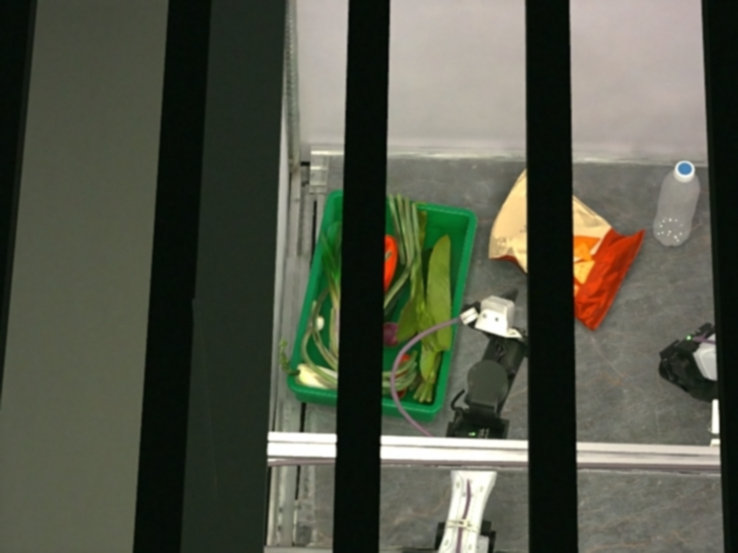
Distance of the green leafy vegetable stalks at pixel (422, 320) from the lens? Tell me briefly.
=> The green leafy vegetable stalks at pixel (422, 320) is at a depth of 4.5 m.
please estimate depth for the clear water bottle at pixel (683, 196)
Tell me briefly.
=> From the lens, the clear water bottle at pixel (683, 196) is about 4.5 m away.
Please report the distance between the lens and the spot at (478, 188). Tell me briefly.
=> From the lens, the spot at (478, 188) is about 4.7 m away.
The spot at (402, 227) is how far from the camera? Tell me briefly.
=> Relative to the camera, the spot at (402, 227) sits at a depth of 4.6 m.
